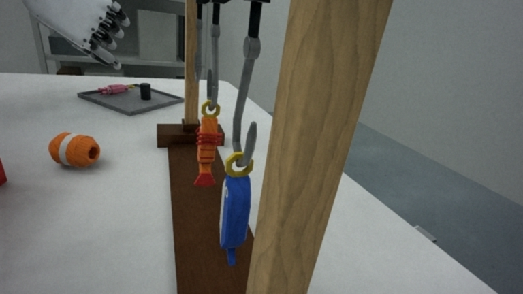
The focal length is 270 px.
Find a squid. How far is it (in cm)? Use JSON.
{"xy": [118, 88], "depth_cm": 49.4}
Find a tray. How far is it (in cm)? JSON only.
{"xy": [135, 105], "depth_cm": 45.5}
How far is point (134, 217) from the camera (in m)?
0.224
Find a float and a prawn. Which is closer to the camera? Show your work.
Float: at (61, 150), depth: about 26.0 cm
Prawn: at (208, 151), depth: about 21.6 cm
Depths: 21.6 < 26.0
Closer: prawn
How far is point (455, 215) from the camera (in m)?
1.597
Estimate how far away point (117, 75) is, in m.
1.865
